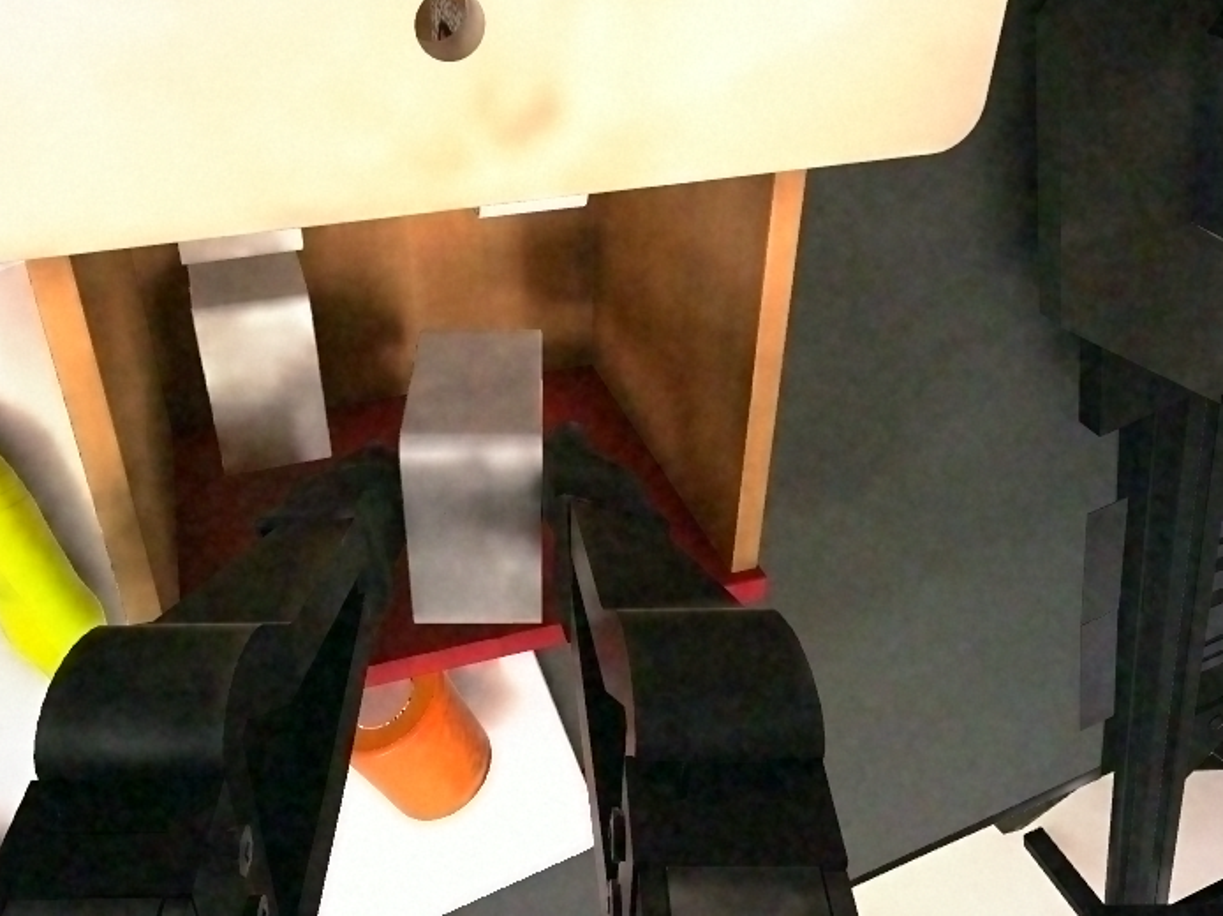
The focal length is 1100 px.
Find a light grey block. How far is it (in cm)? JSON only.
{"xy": [460, 441], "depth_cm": 16.2}
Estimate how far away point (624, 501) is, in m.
0.154
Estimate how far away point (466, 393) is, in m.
0.173
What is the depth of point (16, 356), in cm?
24.1
